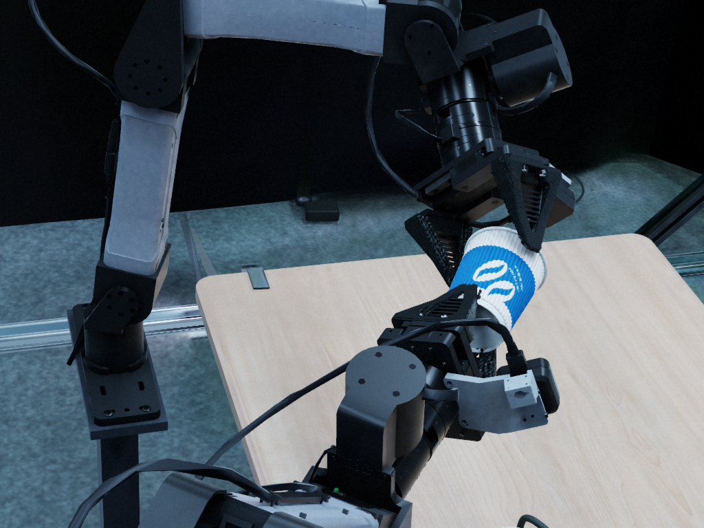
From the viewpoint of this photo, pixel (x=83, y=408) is 2.31 meters away.
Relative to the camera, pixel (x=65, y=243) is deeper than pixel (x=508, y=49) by 1.53 meters.
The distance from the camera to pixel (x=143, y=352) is 1.46 meters.
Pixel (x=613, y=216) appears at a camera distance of 2.93 meters.
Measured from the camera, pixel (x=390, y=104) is 2.77 meters away.
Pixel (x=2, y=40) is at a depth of 2.51 meters.
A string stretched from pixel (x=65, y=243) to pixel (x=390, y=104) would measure 0.72 meters.
